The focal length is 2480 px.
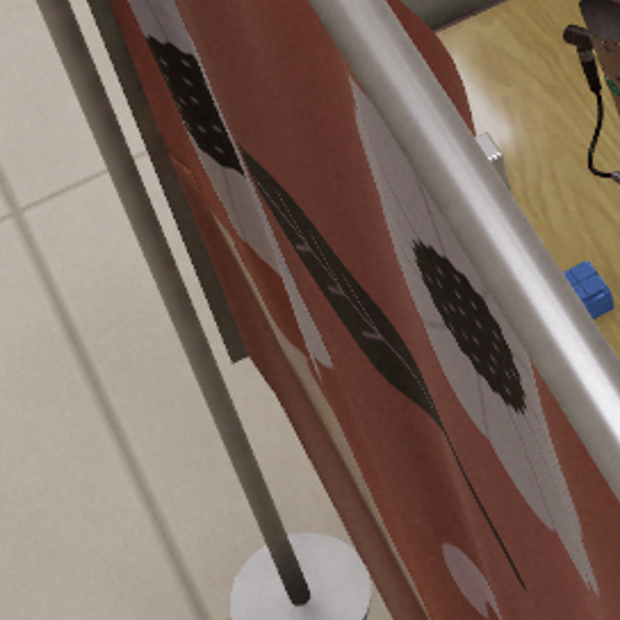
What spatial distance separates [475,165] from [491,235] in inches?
0.90

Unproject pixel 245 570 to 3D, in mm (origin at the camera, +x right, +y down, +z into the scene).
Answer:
(-64, 256, 2456)

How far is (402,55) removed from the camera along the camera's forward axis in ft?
2.103

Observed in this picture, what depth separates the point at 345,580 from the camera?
2.427 metres

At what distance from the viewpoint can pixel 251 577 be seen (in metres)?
2.450

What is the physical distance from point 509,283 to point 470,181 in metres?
0.032

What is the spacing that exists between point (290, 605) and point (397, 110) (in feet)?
5.980

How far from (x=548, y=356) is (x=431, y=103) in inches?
3.29

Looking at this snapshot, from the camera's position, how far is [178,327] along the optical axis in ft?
6.694

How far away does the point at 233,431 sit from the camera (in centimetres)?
217.1

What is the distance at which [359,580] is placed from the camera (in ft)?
7.954

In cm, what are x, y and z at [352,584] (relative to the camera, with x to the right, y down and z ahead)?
(4.1, 26.6, 242.3)

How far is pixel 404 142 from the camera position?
630mm

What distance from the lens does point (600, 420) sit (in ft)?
1.857

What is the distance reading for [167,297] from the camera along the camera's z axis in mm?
2006

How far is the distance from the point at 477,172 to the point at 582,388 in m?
0.070

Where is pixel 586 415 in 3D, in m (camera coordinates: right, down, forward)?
(0.064, 0.024, 0.569)
